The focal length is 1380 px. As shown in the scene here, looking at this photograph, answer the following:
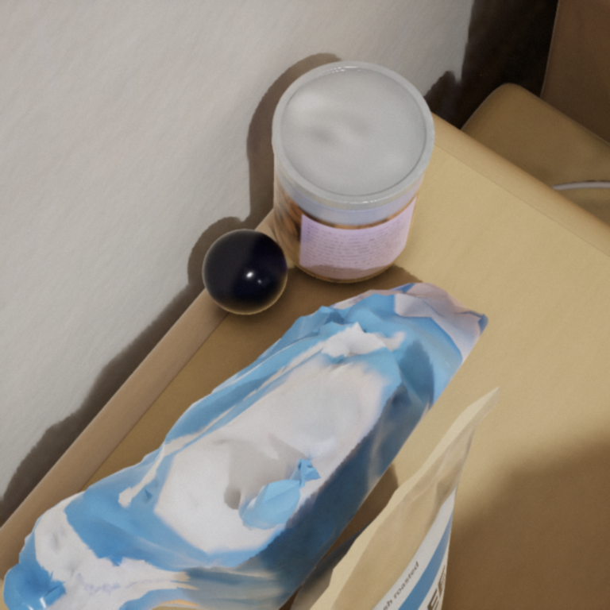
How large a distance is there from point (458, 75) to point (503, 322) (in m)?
0.43

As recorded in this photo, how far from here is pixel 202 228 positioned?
83.2 cm

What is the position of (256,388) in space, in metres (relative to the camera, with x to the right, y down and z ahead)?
(-0.023, 0.039, 0.655)

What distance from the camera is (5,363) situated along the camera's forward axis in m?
0.69

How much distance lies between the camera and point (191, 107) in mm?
700

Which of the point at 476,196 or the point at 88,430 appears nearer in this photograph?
the point at 88,430

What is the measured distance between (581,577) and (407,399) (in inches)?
7.43

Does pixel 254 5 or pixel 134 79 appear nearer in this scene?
pixel 134 79

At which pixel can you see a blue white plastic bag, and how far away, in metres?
[240,547], 0.612 metres

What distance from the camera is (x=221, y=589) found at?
0.68 metres

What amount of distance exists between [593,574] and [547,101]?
1.212 feet

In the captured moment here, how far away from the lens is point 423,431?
2.627 ft

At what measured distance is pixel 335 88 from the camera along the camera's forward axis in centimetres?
75.6

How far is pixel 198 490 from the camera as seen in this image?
1.977 feet

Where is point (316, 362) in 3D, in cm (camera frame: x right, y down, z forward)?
(0.5, 2.7, 64.1)

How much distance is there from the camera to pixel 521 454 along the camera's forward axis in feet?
2.62

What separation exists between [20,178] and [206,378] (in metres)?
0.26

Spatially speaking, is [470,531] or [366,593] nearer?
[366,593]

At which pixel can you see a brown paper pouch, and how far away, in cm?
[418, 550], 63.5 cm
